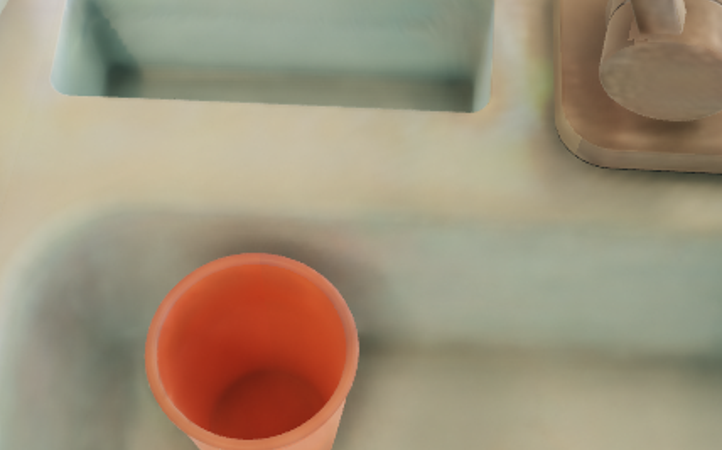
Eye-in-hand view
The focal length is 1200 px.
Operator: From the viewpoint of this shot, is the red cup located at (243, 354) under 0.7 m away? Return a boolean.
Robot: true
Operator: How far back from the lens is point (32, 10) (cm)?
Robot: Point (32, 10) sits about 26.8 cm away.
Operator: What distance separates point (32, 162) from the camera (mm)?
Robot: That's 251 mm.
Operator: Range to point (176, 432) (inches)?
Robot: It's about 11.2 in away.
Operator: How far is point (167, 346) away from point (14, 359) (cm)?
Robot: About 3.0 cm apart.
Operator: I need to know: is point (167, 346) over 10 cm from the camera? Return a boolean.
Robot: true
